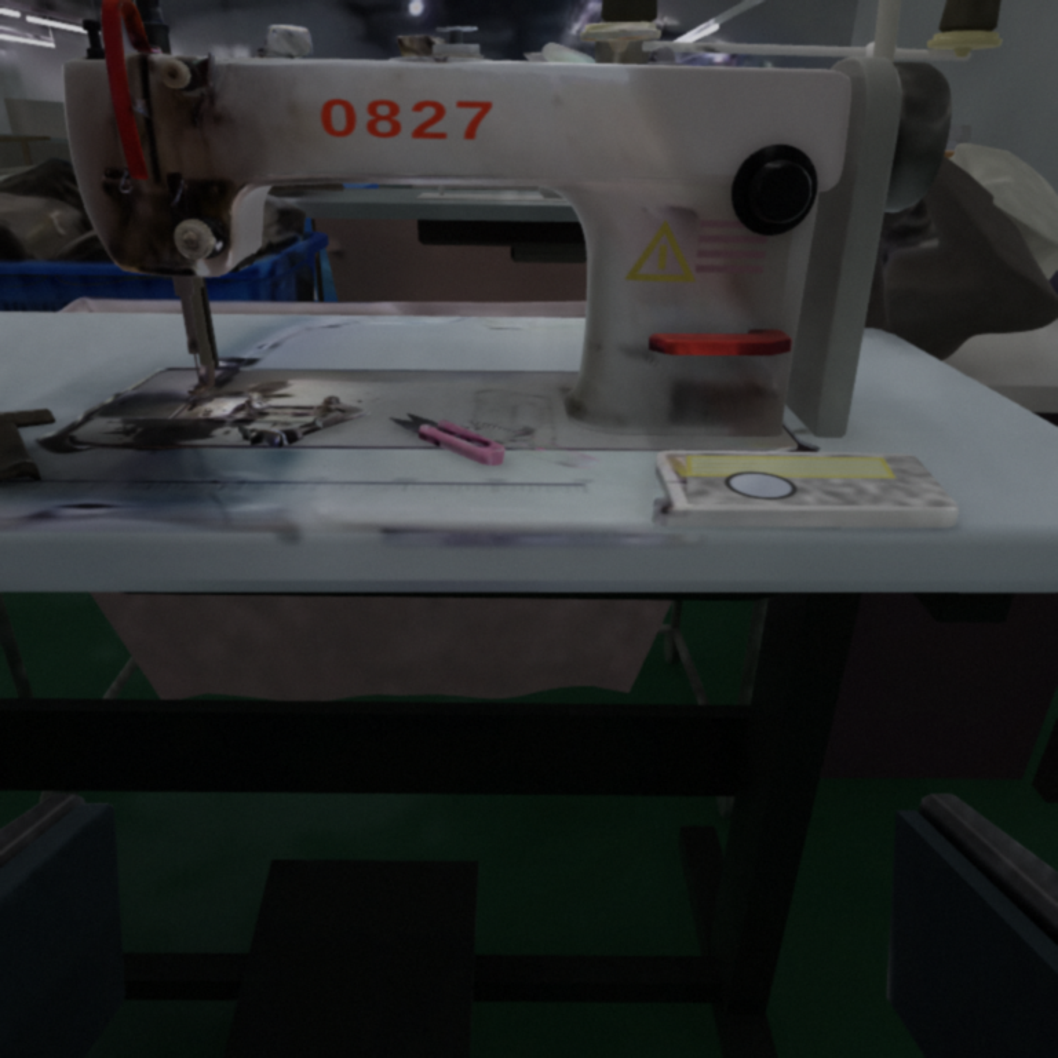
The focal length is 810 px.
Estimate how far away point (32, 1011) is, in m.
0.068
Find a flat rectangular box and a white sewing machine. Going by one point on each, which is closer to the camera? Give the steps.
Flat rectangular box: pixel (827, 492), depth ≈ 43.9 cm
White sewing machine: pixel (199, 179), depth ≈ 49.1 cm
Comparison: 43.9 < 49.1
Closer: flat rectangular box
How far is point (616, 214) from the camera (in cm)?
49.2
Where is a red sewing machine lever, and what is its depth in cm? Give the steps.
Location: (715, 346)
Edges: (649, 342), (792, 342)
Size in the image = 792 − 649 = 143 px
True size ≈ 8.8 cm
Depth = focal length × true size / size in the image = 810 × 8.8 / 143 = 49.8 cm
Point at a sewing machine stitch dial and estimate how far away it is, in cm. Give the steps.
Location: (790, 183)
Edges: (745, 160), (803, 219)
Size in the image = √((803 − 745)² + (219 − 160)²) = 83 px
True size ≈ 5.0 cm
Depth = focal length × true size / size in the image = 810 × 5.0 / 83 = 48.8 cm
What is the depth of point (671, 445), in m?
0.527
